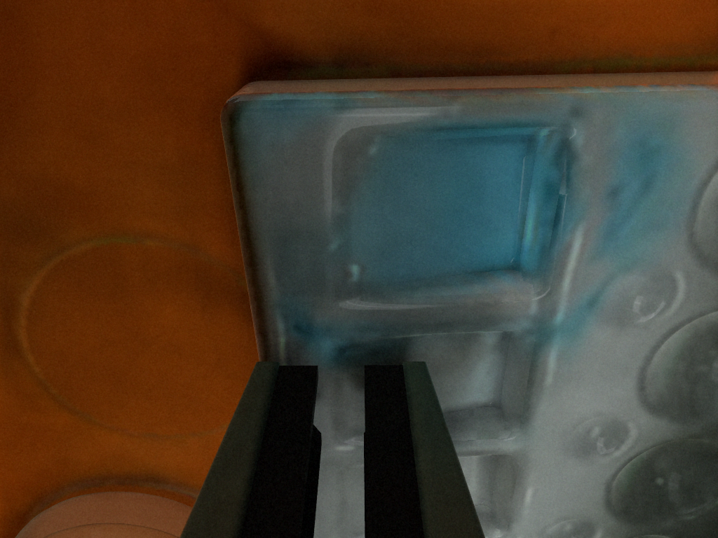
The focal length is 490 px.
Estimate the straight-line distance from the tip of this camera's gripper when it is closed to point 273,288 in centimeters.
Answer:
2.9

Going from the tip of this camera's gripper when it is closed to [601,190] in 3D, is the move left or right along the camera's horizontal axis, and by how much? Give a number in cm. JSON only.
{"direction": "right", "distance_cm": 4.9}

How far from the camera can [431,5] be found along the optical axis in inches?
3.68

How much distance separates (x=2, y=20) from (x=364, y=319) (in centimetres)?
9.0

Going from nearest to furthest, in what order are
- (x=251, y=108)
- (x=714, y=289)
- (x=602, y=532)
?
(x=251, y=108) < (x=714, y=289) < (x=602, y=532)

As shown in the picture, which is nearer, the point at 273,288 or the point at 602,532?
the point at 273,288

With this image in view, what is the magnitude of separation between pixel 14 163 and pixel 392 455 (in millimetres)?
99

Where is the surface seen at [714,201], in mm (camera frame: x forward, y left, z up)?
(100, -74, 14)

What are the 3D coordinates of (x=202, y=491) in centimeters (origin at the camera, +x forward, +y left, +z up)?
(6.9, 2.2, -3.1)

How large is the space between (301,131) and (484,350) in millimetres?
68

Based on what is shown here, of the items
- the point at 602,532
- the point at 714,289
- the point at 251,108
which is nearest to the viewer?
the point at 251,108

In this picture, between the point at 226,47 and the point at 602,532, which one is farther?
the point at 602,532

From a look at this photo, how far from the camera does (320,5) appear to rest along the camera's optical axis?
0.305ft

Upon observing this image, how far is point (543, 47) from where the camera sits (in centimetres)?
9.8

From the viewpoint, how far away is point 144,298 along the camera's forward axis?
121 millimetres

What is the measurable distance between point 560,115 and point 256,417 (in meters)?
0.07

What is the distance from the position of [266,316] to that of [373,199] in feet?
0.11

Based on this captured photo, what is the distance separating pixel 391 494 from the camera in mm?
69

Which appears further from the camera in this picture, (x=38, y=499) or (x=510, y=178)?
(x=38, y=499)

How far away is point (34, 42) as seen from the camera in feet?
0.31

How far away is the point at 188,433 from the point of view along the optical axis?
0.471ft

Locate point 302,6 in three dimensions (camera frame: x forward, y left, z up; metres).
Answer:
(0.093, 0.011, 0.050)

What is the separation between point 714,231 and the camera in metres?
0.10

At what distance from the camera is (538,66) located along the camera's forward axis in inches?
3.92

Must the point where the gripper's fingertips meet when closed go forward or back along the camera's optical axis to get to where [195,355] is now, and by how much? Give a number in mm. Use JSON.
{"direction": "forward", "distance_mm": 33}

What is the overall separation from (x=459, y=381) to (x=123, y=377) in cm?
9.0

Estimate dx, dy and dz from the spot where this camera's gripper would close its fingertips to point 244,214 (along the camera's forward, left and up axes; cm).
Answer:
(-0.7, 1.8, 3.9)
